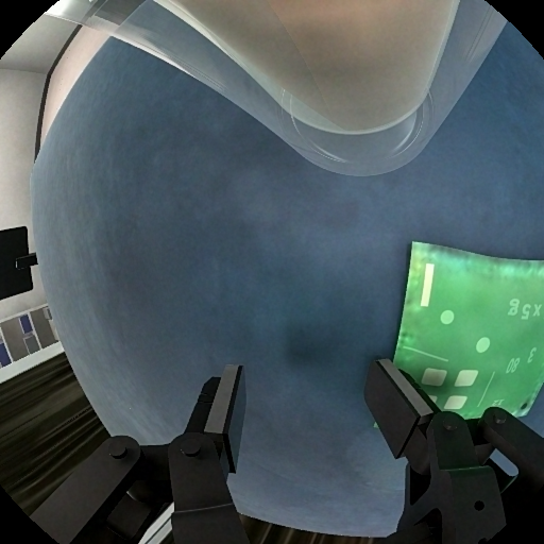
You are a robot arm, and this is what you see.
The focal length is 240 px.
Would you say the spot at x=489, y=329 lies more than 0.16m from where the camera is?
No

Would you say the spot at x=448, y=396 lies more than 0.047m from where the camera is?
Yes

Would you say the spot at x=482, y=291 lies more than 0.04m from where the camera is?
Yes

Would you say the spot at x=218, y=464 lies more than 0.025m from where the camera is?
Yes

Would you say the spot at x=378, y=406 lies more than 0.05m from where the camera is?
Yes

Would you say the spot at x=515, y=298 lies more than 0.04m from where the camera is?
Yes

